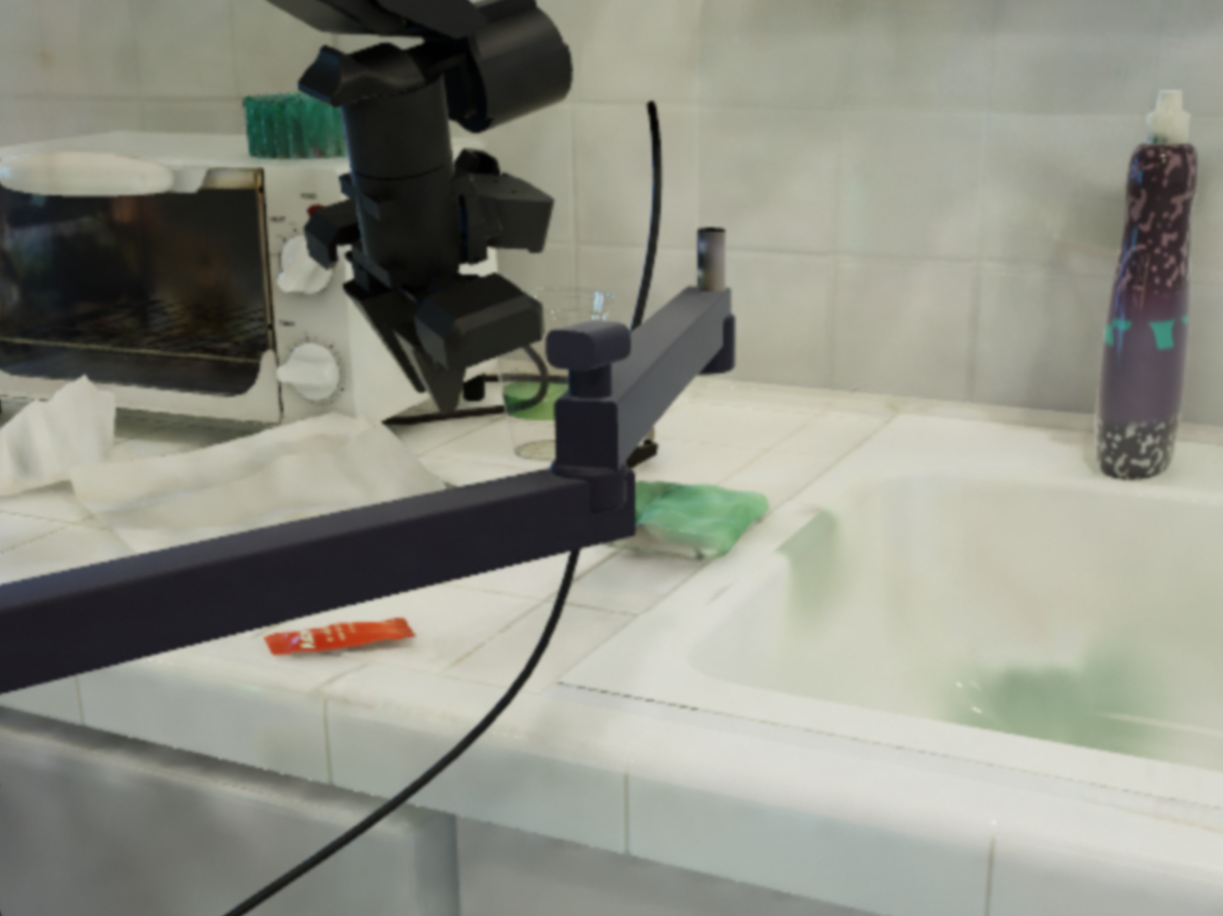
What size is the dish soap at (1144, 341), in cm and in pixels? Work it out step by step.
Actual size ≈ 24.6 cm
Opposite edges: (1131, 480), (1170, 90)
Apparent size = sqrt((1170 - 1131)^2 + (480 - 90)^2) = 392 px
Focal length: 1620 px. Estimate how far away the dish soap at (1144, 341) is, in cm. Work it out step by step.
Depth = focal length * actual size / apparent size = 1620 * 24.6 / 392 = 101.7 cm
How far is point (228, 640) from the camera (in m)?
0.820
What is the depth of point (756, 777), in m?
0.668
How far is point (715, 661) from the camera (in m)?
0.846
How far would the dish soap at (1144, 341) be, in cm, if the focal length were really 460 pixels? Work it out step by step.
Depth = focal length * actual size / apparent size = 460 * 24.6 / 392 = 28.9 cm
